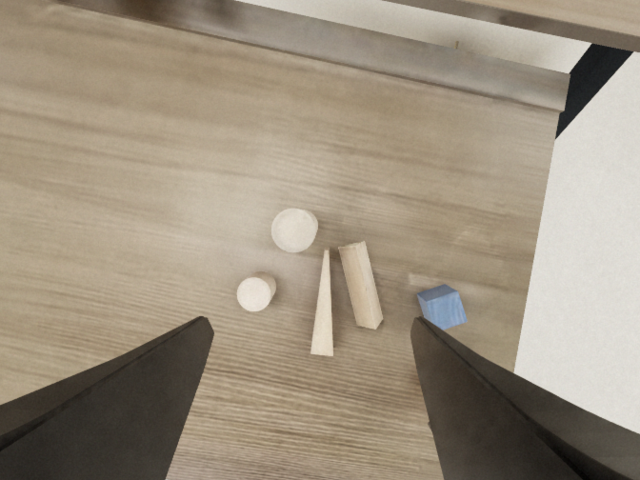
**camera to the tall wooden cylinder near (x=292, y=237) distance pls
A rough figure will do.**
Depth: 8 in.

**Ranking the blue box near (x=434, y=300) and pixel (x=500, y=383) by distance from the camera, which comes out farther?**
I'd go with the blue box near (x=434, y=300).

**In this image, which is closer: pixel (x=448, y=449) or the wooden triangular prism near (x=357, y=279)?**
Should be pixel (x=448, y=449).

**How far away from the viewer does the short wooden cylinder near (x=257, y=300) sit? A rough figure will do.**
Roughly 11 in from the viewpoint.

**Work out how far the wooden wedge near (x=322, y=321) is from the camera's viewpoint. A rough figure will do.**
Maybe 11 in.

